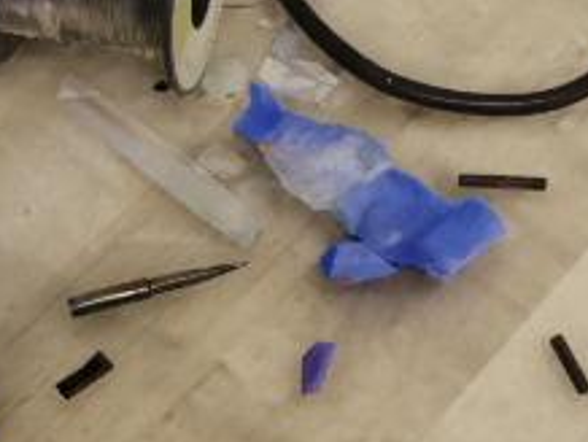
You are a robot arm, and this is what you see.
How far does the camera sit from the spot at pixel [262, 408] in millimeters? The depth at the spot at pixel [262, 408] is 275 mm.
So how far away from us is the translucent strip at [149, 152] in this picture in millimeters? The translucent strip at [149, 152] lies at roughly 312 mm from the camera.
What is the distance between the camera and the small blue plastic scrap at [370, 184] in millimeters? The range from the camera to the small blue plastic scrap at [370, 184] is 299 mm.
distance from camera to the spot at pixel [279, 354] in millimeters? In camera coordinates, the spot at pixel [279, 354] has a depth of 283 mm.
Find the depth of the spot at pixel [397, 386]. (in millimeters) The depth of the spot at pixel [397, 386] is 278 mm.
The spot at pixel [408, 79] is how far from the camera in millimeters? Relative to the camera, the spot at pixel [408, 79] sits at a depth of 323 mm.
